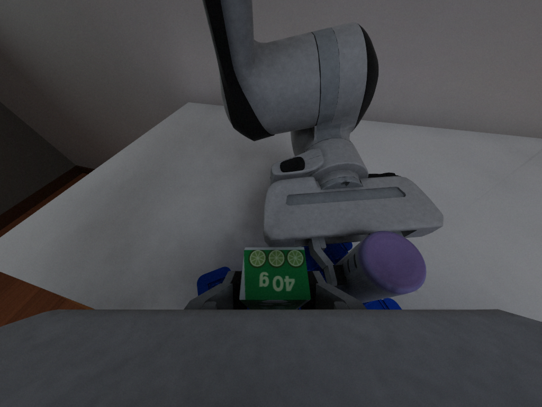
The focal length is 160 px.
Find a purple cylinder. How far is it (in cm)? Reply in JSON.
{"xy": [370, 275], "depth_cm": 12.1}
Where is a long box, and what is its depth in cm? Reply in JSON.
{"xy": [287, 287], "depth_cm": 8.1}
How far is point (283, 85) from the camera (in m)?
0.17
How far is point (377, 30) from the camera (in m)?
0.47
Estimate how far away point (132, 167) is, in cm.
49.3
